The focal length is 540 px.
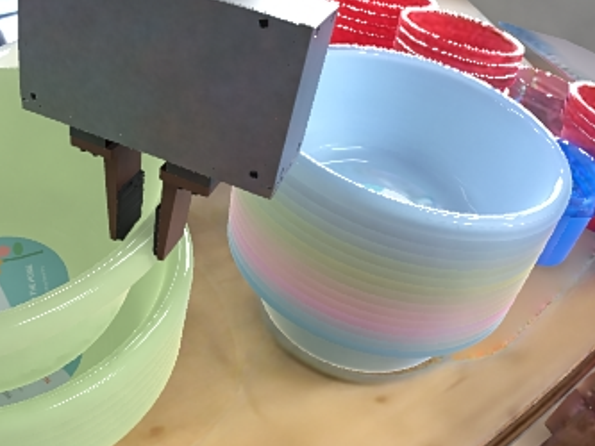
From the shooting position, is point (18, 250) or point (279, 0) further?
point (18, 250)

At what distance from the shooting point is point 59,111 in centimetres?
24.9

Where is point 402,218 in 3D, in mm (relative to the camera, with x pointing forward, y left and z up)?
(397, -78, 3)

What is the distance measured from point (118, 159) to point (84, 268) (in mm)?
217

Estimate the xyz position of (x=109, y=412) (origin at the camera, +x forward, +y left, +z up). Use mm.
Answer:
(330, 124, -127)

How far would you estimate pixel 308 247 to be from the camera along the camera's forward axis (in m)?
0.45

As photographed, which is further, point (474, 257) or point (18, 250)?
point (18, 250)

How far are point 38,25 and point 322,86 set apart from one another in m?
0.43

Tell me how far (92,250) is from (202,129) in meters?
0.28

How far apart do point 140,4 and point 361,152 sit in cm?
48.6

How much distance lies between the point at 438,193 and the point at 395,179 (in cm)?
5.5

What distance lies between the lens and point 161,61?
21.7 centimetres

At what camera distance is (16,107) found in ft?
1.51

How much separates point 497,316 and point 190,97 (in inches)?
15.70

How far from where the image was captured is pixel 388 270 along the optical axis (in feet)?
1.41

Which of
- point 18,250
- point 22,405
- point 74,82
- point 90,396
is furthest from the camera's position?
point 18,250

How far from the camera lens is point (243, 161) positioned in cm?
23.4

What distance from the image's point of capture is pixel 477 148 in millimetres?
616

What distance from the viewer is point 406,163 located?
666mm

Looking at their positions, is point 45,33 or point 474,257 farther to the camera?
point 474,257

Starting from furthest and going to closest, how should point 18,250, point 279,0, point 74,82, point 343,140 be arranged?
point 343,140 → point 18,250 → point 74,82 → point 279,0

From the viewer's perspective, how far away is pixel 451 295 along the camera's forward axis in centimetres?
44.1

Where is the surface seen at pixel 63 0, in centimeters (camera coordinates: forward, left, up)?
(21.2, 10.3, 10.0)
